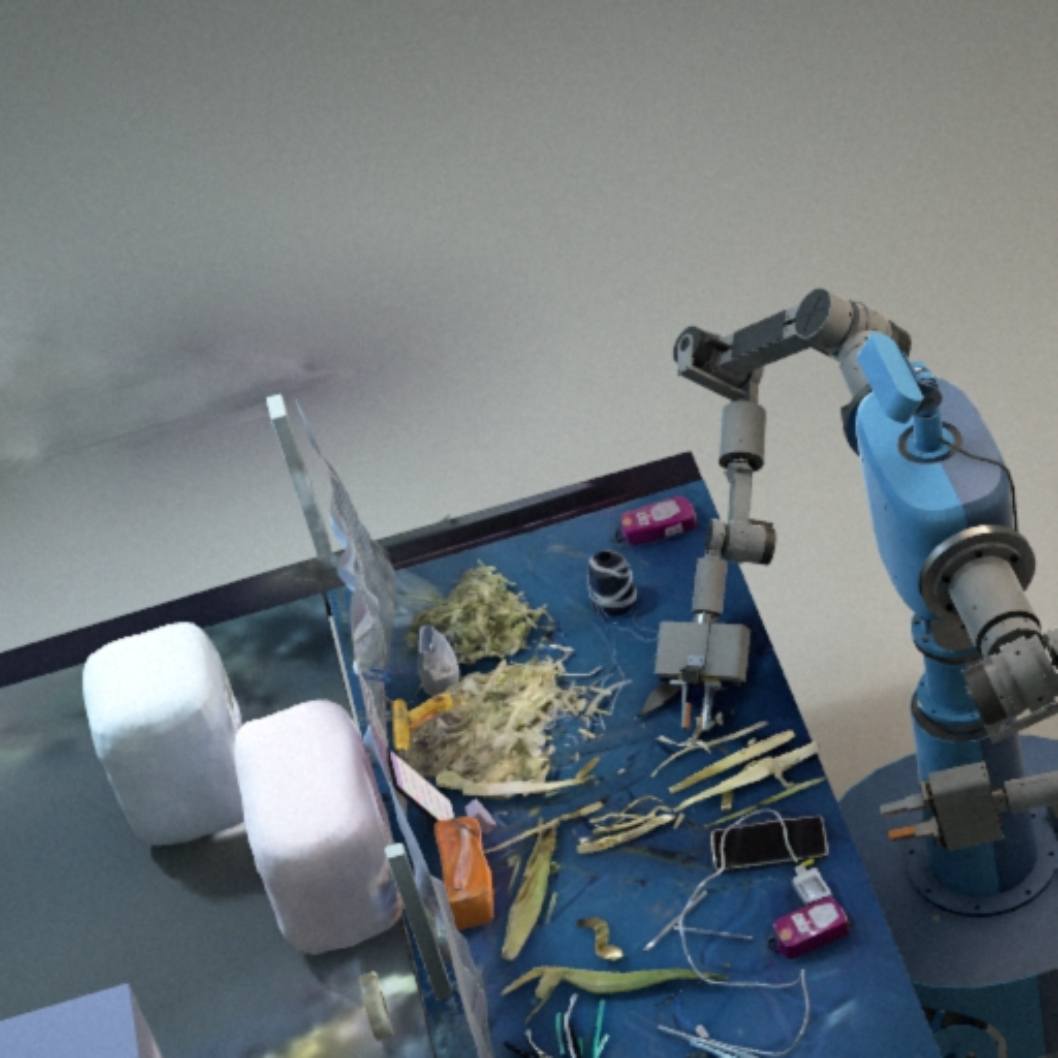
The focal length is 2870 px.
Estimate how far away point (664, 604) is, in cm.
464.3
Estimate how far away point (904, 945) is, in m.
4.606
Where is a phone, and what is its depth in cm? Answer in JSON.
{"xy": [410, 784], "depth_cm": 430.6}
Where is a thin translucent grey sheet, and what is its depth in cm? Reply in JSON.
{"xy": [381, 583], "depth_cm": 474.1}
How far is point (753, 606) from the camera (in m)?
4.601
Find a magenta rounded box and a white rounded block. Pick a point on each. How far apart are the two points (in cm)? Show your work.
Magenta rounded box: at (649, 527), depth ≈ 473.5 cm
White rounded block: at (304, 788), depth ≈ 412.9 cm
Difference in the image plane ≈ 64.3 cm
Depth difference = 473.5 - 412.9 = 60.6 cm
Distance = sqrt(difference in the image plane^2 + depth difference^2) = sqrt(64.3^2 + 60.6^2) = 88.4 cm
